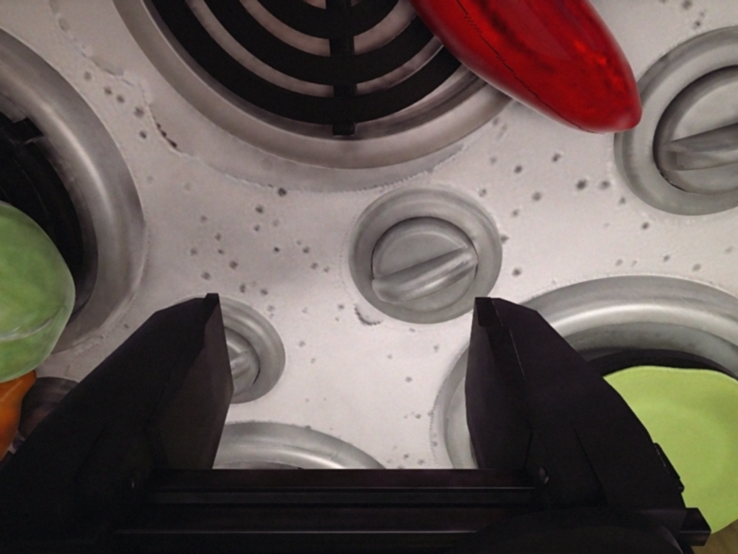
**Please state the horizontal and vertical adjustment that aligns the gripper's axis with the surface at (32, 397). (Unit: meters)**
left by 0.149 m / down by 0.096 m

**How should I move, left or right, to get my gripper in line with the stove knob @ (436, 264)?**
right

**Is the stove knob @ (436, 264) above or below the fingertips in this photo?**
above

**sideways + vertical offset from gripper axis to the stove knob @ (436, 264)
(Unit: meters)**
right by 0.027 m / down by 0.012 m

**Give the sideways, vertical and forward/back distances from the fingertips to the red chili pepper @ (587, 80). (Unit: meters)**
right by 0.053 m / up by 0.049 m / forward by 0.030 m

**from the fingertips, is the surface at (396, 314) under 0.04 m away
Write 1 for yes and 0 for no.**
0

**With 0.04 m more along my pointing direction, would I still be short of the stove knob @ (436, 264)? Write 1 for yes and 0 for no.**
1

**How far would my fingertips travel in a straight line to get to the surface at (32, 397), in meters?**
0.198 m

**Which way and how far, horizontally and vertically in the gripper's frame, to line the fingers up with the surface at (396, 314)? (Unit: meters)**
right by 0.015 m / down by 0.039 m

